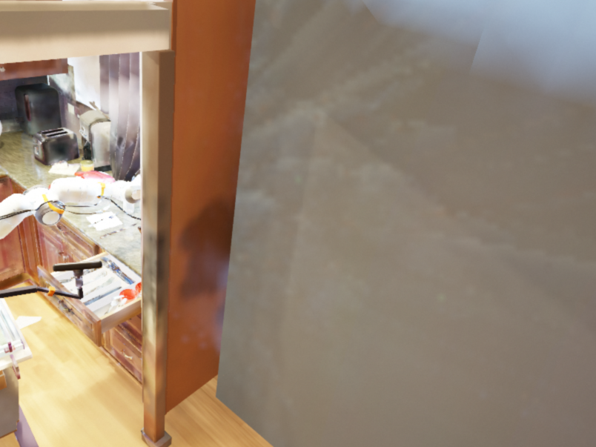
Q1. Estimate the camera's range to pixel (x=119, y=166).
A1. Roughly 3.00 metres.

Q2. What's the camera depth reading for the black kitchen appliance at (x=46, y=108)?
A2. Roughly 3.34 metres.

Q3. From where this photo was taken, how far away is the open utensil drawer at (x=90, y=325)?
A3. Roughly 2.11 metres.

